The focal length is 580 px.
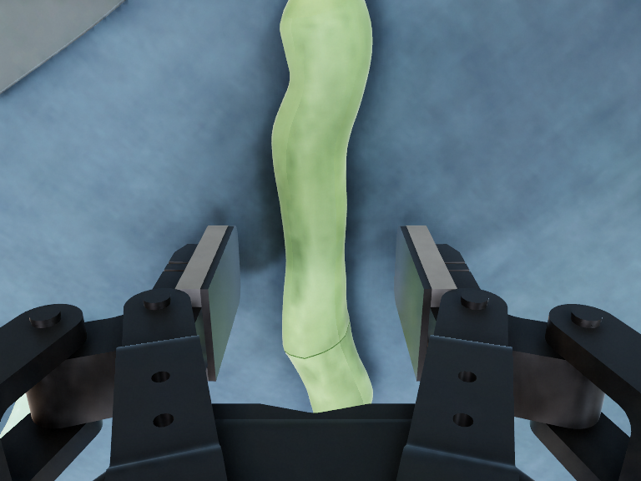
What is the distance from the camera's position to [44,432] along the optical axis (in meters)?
0.10

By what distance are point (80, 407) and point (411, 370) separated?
0.351ft

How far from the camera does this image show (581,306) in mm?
103

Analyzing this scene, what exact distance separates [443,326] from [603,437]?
35mm

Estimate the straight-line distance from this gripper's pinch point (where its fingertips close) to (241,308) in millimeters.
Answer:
33

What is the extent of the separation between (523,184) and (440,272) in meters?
0.04

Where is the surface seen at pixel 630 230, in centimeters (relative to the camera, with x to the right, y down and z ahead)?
(8.2, -0.3, 15.5)

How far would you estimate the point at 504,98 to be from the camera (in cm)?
13.5

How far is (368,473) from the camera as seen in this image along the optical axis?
71mm

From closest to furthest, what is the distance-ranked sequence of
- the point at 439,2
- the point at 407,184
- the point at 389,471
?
the point at 389,471, the point at 439,2, the point at 407,184

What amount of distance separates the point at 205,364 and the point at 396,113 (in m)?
0.07

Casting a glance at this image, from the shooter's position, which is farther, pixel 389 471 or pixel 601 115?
pixel 601 115

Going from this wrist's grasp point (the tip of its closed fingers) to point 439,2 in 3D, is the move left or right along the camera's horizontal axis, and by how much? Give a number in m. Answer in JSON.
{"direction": "right", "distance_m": 0.026}

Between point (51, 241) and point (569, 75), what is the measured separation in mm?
136

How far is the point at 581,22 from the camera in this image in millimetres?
126

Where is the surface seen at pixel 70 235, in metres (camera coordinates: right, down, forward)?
(-0.067, -0.001, 0.155)

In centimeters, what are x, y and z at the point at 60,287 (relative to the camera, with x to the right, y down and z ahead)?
(-7.4, 1.3, 16.5)

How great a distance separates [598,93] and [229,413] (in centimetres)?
10.9

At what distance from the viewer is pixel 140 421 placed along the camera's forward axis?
2.79 inches

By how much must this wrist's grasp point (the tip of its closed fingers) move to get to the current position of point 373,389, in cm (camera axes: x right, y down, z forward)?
(1.8, 4.1, 4.0)

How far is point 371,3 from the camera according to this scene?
0.405 feet

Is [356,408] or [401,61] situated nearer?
[356,408]

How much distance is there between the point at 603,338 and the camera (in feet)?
0.32

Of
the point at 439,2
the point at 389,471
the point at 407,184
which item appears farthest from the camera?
the point at 407,184

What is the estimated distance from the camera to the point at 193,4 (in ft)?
0.41

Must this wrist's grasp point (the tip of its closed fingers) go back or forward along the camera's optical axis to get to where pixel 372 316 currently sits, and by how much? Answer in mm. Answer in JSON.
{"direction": "forward", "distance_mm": 23}
